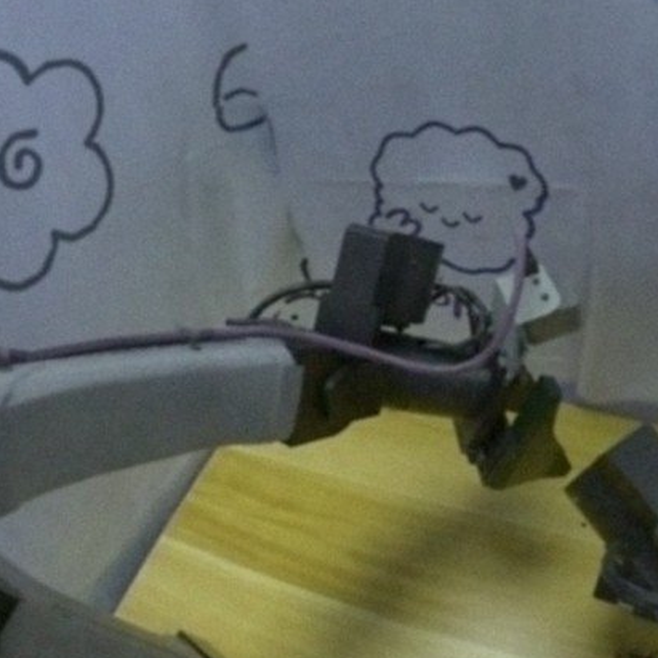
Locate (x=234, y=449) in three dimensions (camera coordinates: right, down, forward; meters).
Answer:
(-0.125, 0.151, 0.731)

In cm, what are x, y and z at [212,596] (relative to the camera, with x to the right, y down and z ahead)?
(-13.8, 28.0, 57.0)

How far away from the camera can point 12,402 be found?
191mm

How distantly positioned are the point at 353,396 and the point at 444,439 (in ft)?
1.171

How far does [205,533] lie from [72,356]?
467 mm

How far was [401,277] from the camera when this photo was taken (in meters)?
0.373

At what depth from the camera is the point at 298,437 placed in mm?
320

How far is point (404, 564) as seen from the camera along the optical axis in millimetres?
545

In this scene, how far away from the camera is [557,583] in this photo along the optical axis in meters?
0.483

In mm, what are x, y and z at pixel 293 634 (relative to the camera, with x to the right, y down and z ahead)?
(-45, 298, 513)

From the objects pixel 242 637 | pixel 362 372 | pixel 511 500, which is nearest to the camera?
pixel 362 372

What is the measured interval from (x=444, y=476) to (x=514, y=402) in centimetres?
17.0

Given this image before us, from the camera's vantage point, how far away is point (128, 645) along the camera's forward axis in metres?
0.271

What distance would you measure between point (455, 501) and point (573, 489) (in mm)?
309

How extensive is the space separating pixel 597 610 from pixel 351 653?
245 mm

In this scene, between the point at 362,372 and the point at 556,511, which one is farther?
the point at 556,511

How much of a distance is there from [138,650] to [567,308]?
1.095 ft

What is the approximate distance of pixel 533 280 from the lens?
37.0 cm

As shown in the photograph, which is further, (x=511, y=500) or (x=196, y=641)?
(x=511, y=500)

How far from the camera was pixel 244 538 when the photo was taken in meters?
0.619

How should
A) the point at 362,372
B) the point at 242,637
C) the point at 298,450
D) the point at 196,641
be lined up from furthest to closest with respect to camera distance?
the point at 298,450 → the point at 242,637 → the point at 196,641 → the point at 362,372

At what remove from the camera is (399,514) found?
0.594m
